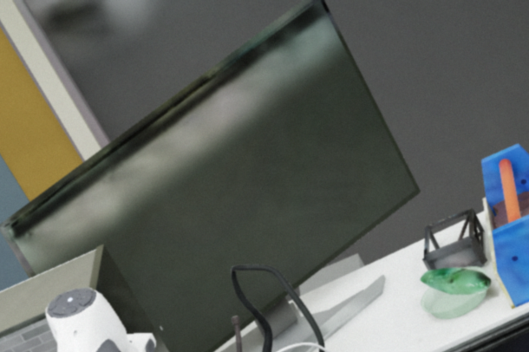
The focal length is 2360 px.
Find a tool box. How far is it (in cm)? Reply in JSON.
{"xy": [527, 258], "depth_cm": 343.8}
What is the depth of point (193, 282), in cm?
361.7
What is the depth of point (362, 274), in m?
3.796
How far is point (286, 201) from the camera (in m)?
3.653
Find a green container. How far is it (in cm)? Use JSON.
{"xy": [461, 296], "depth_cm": 358.5}
